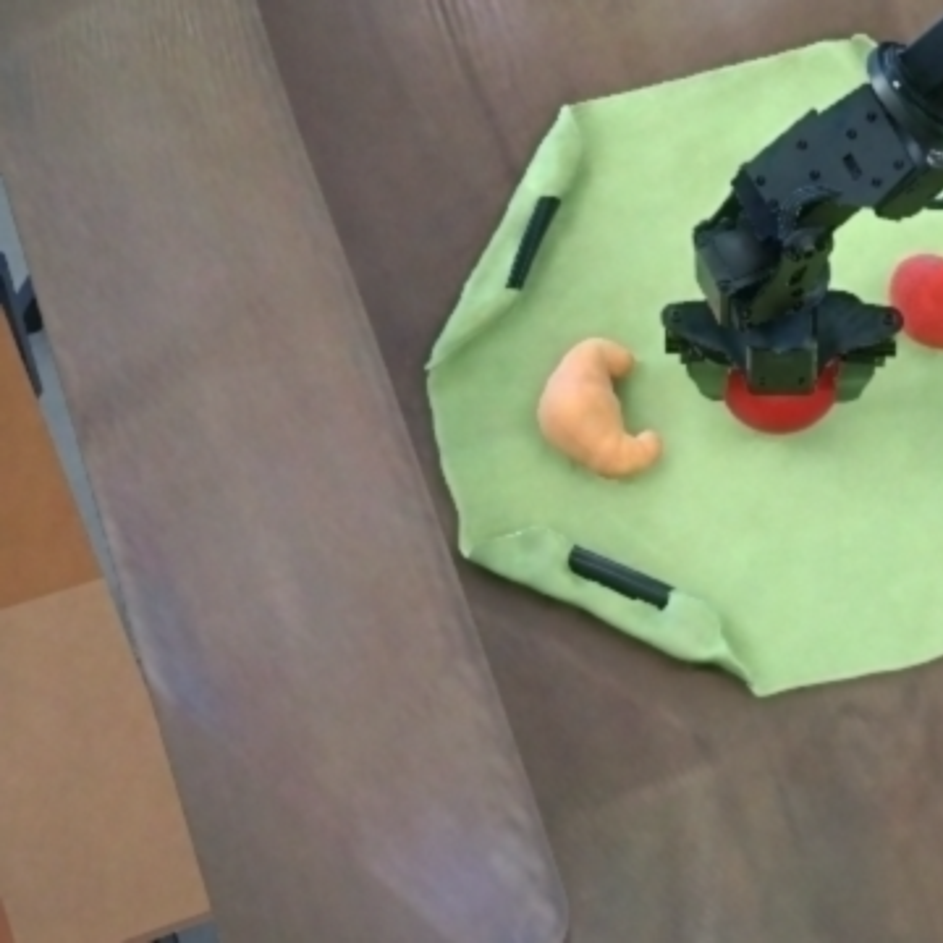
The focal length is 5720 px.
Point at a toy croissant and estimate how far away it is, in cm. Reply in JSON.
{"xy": [593, 441], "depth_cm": 245.9}
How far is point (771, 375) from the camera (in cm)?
238.3
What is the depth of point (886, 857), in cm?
240.5
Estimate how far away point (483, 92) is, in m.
2.554
